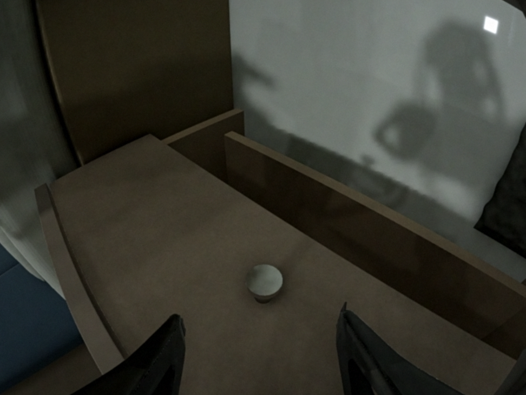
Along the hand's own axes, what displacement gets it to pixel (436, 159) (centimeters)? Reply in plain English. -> To get to pixel (436, 159): 20.1 centimeters to the right, 1.8 centimeters up and 17.9 centimeters forward.
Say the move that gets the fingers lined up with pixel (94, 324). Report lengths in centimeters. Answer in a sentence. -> The move is 10.8 centimeters to the left and 5.4 centimeters down.
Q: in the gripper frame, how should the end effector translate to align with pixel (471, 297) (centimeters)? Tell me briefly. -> Adjust 26.1 centimeters to the right and 12.6 centimeters down.
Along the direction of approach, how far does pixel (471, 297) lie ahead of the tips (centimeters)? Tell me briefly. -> That'd be 9.6 centimeters.
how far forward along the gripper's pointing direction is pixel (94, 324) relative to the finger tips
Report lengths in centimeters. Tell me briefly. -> Estimated 2.5 centimeters.
